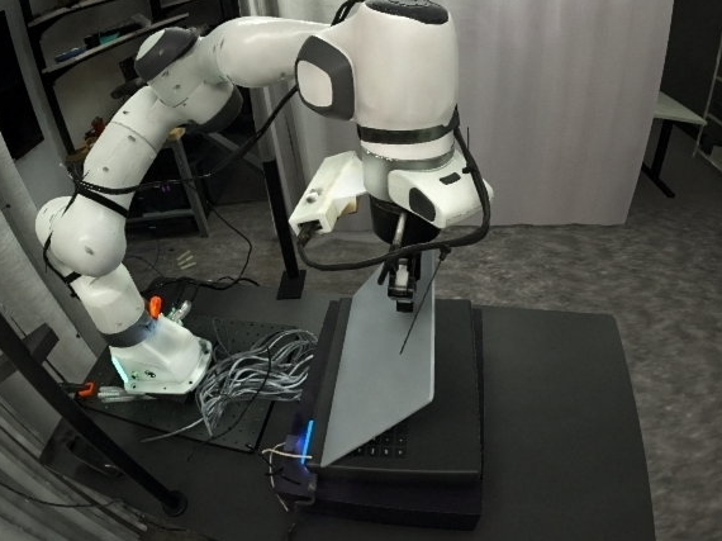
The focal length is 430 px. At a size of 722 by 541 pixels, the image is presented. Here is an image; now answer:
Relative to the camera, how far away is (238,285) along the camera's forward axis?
1.065 meters

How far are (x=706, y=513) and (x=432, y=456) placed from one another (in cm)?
155.8

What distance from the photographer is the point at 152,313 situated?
762mm

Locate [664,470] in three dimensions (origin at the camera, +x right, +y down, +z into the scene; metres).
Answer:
(1.230, 0.814, 1.306)

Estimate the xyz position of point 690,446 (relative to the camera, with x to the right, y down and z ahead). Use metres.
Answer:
(1.417, 0.756, 1.354)

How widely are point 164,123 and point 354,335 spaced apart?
49.0 centimetres

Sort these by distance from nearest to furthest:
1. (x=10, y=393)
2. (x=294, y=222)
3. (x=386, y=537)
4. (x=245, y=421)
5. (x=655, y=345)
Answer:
(x=294, y=222) → (x=386, y=537) → (x=245, y=421) → (x=10, y=393) → (x=655, y=345)

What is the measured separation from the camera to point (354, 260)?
2508 mm

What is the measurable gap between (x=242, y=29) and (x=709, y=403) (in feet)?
7.433

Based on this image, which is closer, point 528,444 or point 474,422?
point 474,422

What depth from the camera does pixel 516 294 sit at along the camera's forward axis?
2.183 m

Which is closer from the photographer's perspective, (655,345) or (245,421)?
(245,421)

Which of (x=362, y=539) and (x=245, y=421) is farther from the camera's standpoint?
(x=245, y=421)

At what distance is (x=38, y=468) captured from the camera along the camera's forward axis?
88.8 centimetres

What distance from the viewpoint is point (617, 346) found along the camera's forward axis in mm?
793

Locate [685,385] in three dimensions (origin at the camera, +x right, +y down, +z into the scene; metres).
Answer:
(1.552, 0.547, 1.590)

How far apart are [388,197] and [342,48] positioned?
0.463 feet

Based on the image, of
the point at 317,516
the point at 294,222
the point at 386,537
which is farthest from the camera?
the point at 317,516

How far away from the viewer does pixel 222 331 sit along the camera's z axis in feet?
3.034

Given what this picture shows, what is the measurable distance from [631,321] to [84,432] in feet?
7.657

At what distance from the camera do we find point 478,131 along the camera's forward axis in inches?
88.83

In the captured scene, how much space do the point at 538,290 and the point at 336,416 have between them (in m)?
1.894

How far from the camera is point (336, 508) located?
568 millimetres
